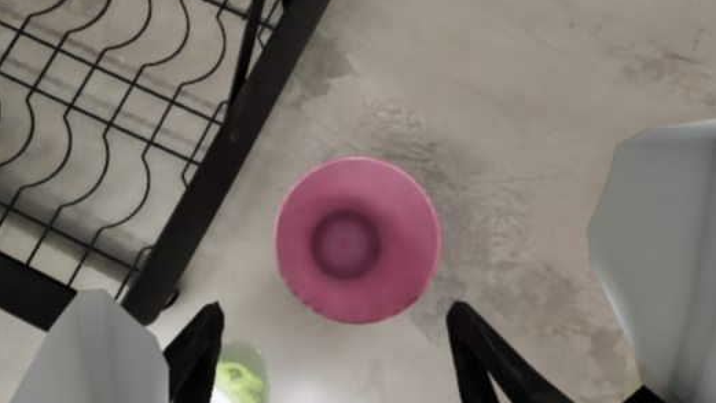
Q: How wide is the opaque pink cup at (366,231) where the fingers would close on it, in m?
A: 0.080 meters wide.
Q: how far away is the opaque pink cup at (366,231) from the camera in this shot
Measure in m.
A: Roughly 0.232 meters from the viewpoint.
